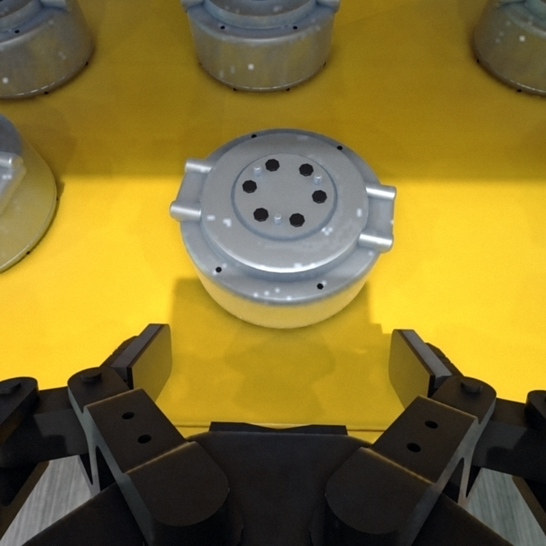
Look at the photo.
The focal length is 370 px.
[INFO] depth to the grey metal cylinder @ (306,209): 15.5 cm
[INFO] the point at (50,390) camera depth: 10.3 cm
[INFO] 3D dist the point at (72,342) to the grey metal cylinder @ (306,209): 12.8 cm
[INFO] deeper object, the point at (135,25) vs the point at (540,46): the point at (135,25)
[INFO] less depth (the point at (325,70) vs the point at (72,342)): the point at (72,342)
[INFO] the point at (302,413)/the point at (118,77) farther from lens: the point at (118,77)
